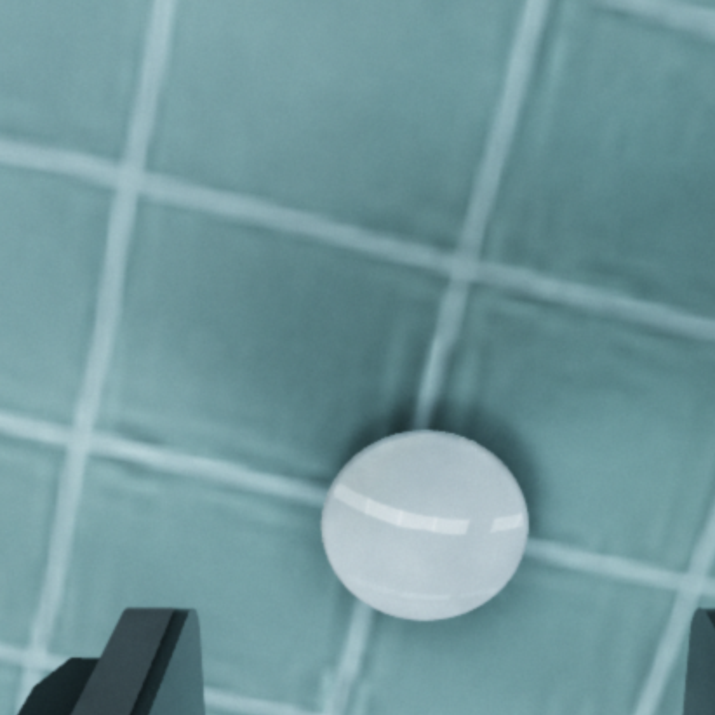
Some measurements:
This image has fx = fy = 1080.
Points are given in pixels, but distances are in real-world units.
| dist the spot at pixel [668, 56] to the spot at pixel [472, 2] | 2.7 cm |
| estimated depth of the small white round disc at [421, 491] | 14.9 cm |
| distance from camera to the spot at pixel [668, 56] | 14.1 cm |
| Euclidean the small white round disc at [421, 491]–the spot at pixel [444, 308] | 2.6 cm |
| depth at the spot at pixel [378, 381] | 15.6 cm |
